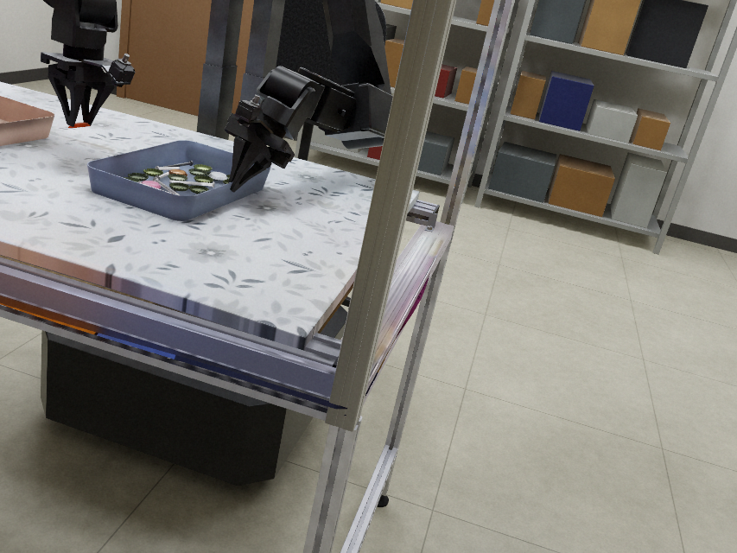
Seen from the camera, the point at (273, 73) lies at a depth of 1.13 m.
The distance between the camera and the point at (237, 541) comes out to 1.51 m.
The distance separating the point at (285, 502) and the point at (226, 445) is roughly 0.20 m.
Looking through the camera, the point at (94, 193) is about 1.08 m away.
The depth of the point at (429, 448) is 1.94 m.
The Euclidean distance from the point at (94, 193) to the point at (273, 73) measures 0.32 m.
The point at (226, 445) has a depth from the camera of 1.57 m.
